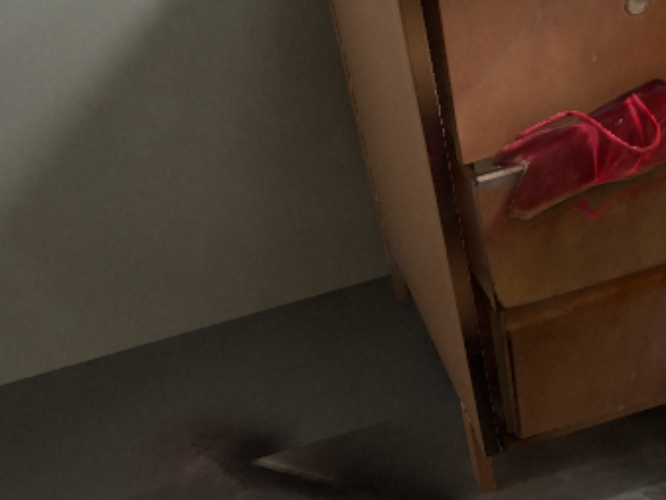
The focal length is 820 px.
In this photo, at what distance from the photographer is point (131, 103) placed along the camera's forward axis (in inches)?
53.25

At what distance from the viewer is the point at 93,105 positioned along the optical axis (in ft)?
4.412

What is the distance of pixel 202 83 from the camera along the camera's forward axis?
1.356 m

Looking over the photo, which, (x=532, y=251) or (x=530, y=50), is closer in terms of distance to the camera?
(x=530, y=50)

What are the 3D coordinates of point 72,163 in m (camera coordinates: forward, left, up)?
(1.382, 0.430, 0.142)

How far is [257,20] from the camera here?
1324 mm

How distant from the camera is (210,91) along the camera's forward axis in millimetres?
1364

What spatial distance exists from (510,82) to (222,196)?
0.800 m

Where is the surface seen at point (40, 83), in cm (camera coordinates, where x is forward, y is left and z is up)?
(131.6, 45.6, 25.8)

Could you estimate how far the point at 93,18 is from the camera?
128.4 centimetres

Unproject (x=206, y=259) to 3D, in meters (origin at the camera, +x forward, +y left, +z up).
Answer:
(1.504, 0.229, -0.019)

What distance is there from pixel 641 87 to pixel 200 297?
3.227 feet

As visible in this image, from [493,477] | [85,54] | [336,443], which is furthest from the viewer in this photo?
[85,54]

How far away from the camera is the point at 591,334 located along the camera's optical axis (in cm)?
87.2

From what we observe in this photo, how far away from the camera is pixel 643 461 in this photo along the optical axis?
104.9 cm

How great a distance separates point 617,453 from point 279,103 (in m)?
0.766

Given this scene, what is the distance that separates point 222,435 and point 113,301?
376mm

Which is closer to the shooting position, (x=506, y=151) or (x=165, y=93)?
(x=506, y=151)

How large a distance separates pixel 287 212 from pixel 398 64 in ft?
2.351

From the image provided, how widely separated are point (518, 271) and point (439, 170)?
12.9 cm

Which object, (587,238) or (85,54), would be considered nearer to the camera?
(587,238)

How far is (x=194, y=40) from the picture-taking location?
52.06 inches

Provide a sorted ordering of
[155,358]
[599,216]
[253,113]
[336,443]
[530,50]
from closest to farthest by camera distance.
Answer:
[530,50] < [599,216] < [336,443] < [253,113] < [155,358]
